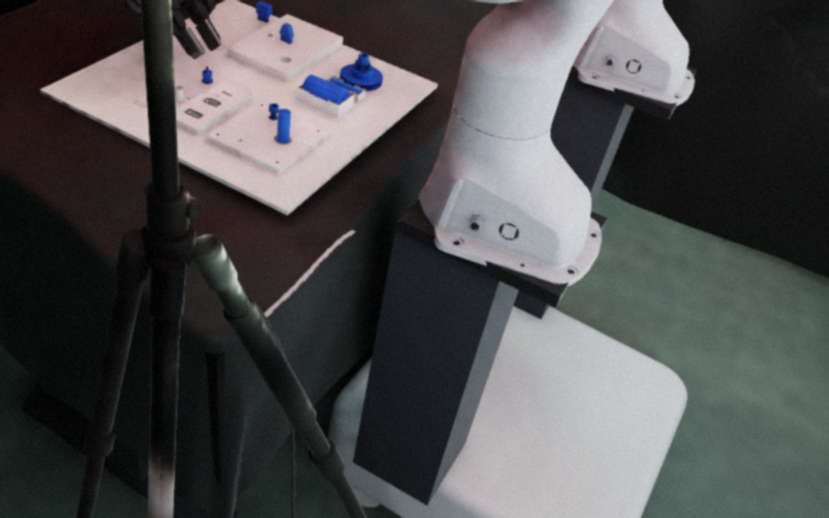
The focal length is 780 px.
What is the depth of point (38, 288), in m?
0.926
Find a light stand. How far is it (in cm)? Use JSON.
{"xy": [165, 230], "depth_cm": 59.5}
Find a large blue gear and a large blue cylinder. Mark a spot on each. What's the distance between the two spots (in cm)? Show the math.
Large blue gear: pixel (350, 78), depth ≈ 111.5 cm
Large blue cylinder: pixel (329, 91), depth ≈ 104.5 cm
Offset across the image ≈ 4.0 cm
Depth offset = 111.5 − 104.5 = 7.0 cm
Straight-line distance = √(offset across the image² + depth offset²) = √(4.0² + 7.0²) = 8.1 cm
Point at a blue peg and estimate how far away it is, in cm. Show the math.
Position in the image: (286, 126)
Edges: (283, 143), (284, 109)
Size in pixels = √((284 − 283)² + (143 − 109)²) = 34 px
Actual size ≈ 4.4 cm
Distance from the camera = focal length × actual size / size in pixels = 780 × 4.4 / 34 = 100.9 cm
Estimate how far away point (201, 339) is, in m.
0.771
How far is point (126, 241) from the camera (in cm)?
61.0
